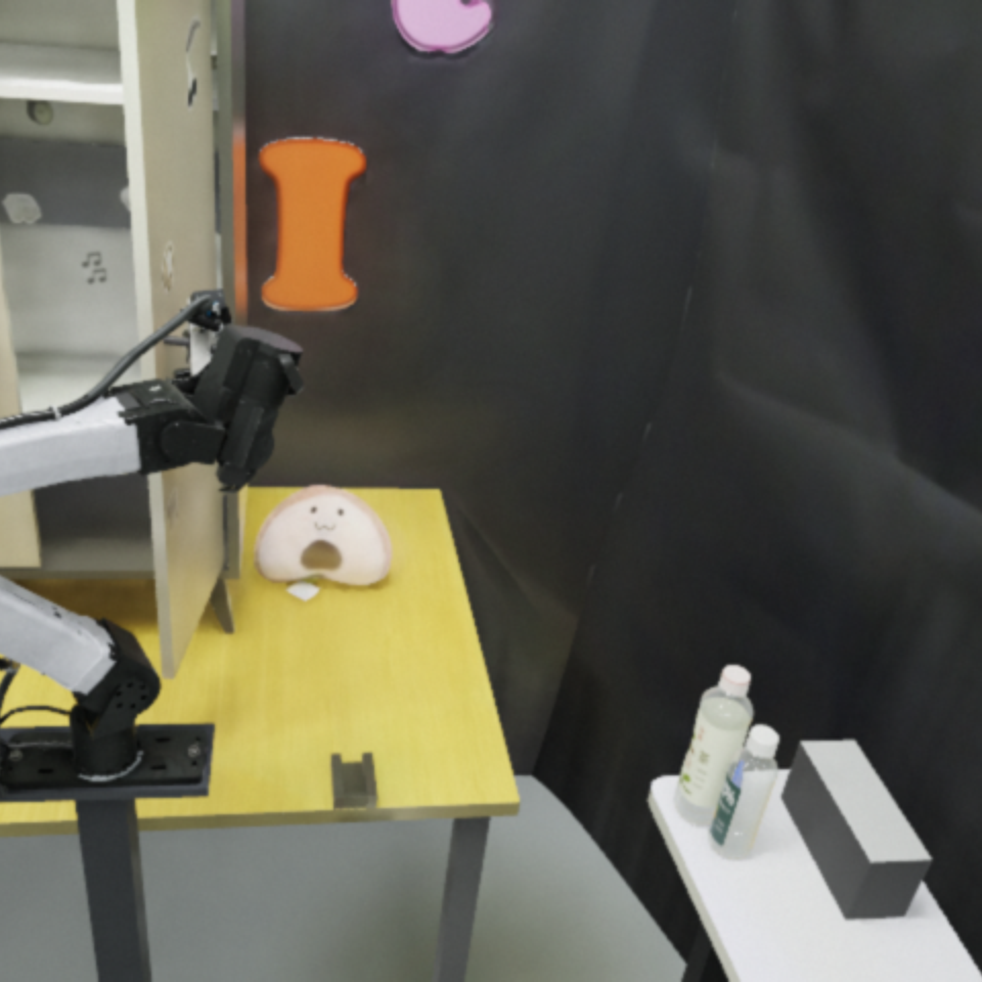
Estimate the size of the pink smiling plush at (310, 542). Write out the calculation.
Physical size ≈ 21.7 cm
Edge pixels: (253, 558), (382, 523)
Size in pixels = sqrt((382 - 253)^2 + (558 - 523)^2) = 134 px
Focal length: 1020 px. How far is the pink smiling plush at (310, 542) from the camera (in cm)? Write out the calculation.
Distance = focal length * physical size / size in pixels = 1020 * 21.7 / 134 = 165.2 cm
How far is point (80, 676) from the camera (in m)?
0.942
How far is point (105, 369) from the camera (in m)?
1.559
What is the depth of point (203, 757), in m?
1.053
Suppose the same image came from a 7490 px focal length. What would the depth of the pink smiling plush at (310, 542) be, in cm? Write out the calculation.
Distance = focal length * physical size / size in pixels = 7490 * 21.7 / 134 = 1212.9 cm
